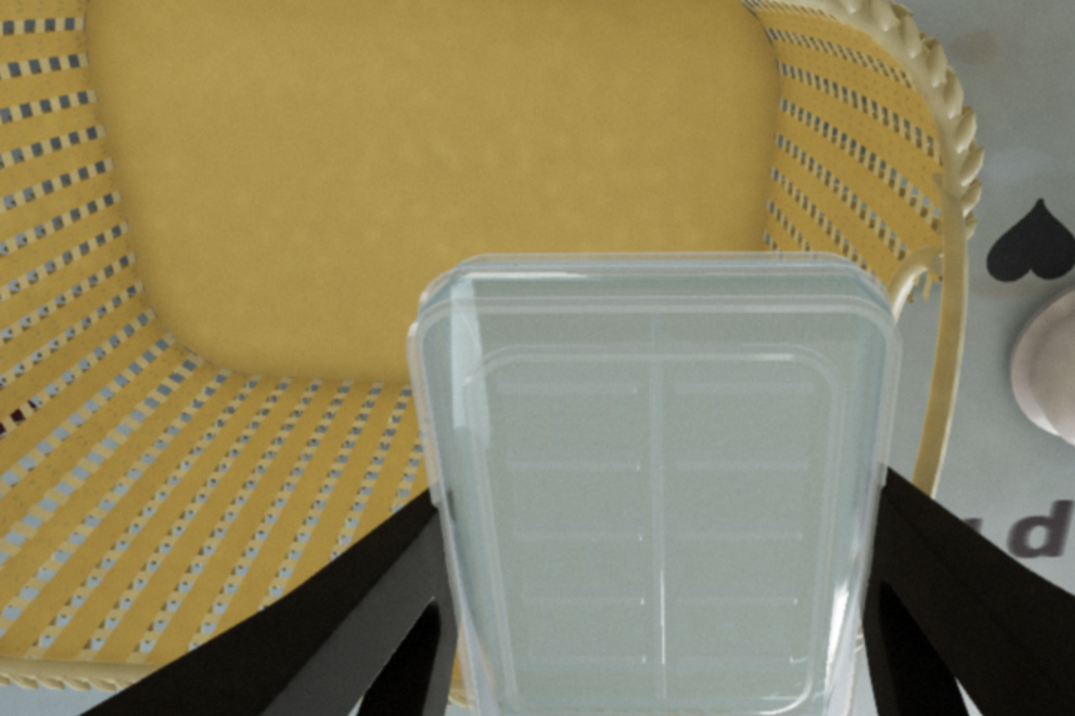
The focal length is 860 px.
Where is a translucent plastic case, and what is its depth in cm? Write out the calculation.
Location: (623, 573)
Opposite edges: (431, 500), (879, 500)
Apparent size = 879 - 431 = 448 px
Physical size ≈ 5.3 cm
Depth = focal length · physical size / apparent size = 860 · 5.3 / 448 = 10.2 cm
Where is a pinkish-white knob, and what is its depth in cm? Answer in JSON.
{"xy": [1071, 377], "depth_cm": 21.9}
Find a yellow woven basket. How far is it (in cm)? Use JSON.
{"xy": [645, 119], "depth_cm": 20.6}
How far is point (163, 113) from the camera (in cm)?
20.6
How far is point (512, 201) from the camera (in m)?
0.216
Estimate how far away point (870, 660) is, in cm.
10.3
